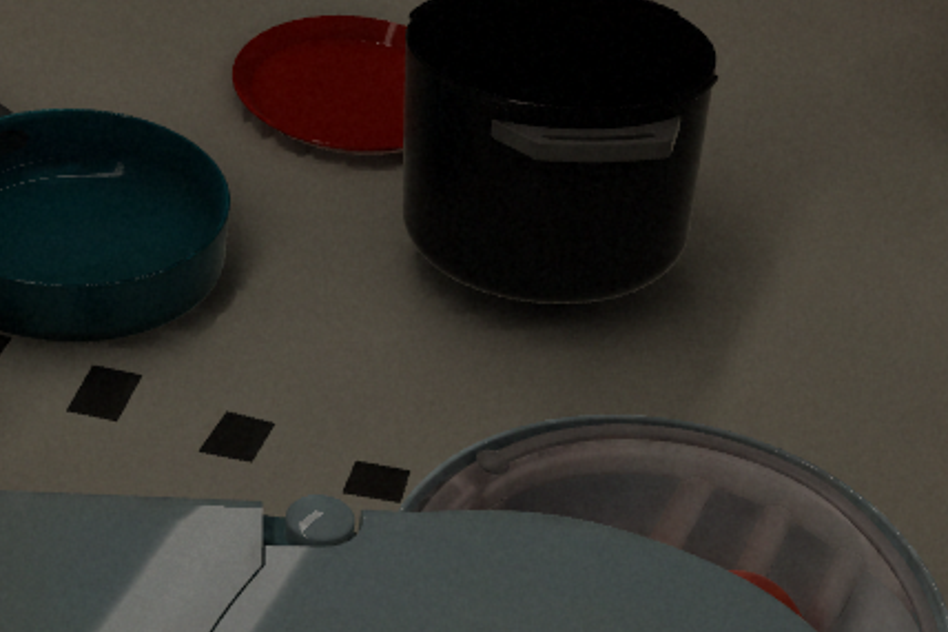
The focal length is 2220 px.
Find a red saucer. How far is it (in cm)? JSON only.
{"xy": [291, 80], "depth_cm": 91.5}
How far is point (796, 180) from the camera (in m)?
0.91
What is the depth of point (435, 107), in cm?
77.3
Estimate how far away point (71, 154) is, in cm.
84.5
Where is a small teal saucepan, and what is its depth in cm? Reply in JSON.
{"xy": [3, 238], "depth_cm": 81.2}
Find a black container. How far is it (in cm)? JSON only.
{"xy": [552, 198], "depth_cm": 77.1}
